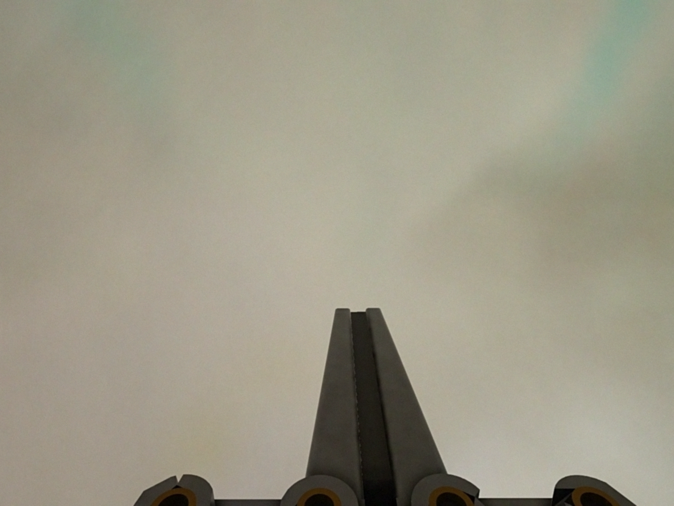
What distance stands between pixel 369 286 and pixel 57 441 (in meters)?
0.553

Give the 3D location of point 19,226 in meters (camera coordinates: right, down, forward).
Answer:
(-0.595, -0.050, 0.764)

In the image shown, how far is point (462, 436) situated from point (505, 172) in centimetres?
26.1

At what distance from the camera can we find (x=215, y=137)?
588 mm

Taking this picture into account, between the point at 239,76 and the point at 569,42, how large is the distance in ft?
1.370

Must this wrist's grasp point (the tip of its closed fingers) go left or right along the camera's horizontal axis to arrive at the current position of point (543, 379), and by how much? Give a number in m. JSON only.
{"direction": "right", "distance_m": 0.180}

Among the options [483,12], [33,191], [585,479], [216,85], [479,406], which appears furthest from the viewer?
[33,191]

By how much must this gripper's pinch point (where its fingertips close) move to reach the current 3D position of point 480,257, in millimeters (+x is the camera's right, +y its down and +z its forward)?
(137, -23, 282)

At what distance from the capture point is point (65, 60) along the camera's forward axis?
79.4 cm

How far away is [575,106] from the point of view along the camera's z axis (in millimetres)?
393

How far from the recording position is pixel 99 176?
2.254 feet

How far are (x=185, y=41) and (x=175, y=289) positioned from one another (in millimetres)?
398

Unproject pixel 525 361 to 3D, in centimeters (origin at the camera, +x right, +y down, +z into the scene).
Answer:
(17.4, 10.0, 37.5)

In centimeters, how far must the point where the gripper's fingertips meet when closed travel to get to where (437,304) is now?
30.8

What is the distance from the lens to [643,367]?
0.338 m

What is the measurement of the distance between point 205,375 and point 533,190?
0.440 metres

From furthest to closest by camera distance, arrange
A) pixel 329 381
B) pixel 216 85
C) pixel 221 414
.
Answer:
pixel 216 85, pixel 221 414, pixel 329 381

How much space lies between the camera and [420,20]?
0.479m

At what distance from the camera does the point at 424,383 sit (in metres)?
0.410

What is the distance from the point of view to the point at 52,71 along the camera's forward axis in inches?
31.75

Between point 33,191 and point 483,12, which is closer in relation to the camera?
point 483,12

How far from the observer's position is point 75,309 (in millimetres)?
657

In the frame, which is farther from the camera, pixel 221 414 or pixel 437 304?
pixel 221 414

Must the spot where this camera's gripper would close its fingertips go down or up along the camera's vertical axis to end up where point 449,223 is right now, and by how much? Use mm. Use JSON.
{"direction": "up", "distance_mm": 59}

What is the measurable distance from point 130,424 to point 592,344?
0.574 meters

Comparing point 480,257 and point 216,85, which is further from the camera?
point 216,85

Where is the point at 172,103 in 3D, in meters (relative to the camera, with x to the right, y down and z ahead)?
(-0.258, -0.235, 0.640)
